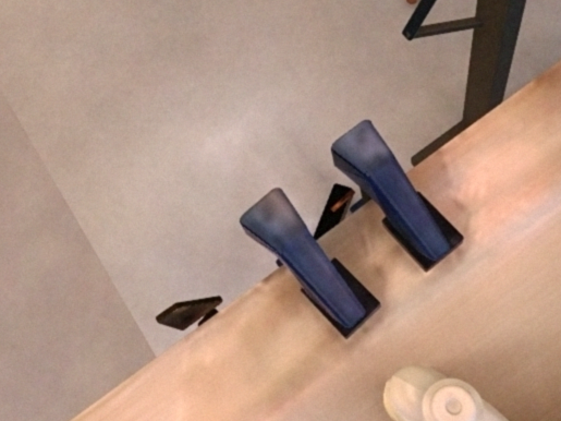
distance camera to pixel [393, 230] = 32 centimetres
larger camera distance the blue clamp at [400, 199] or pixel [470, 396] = The blue clamp at [400, 199]
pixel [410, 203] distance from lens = 30 centimetres
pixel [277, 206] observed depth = 30 centimetres
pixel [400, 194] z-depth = 30 centimetres
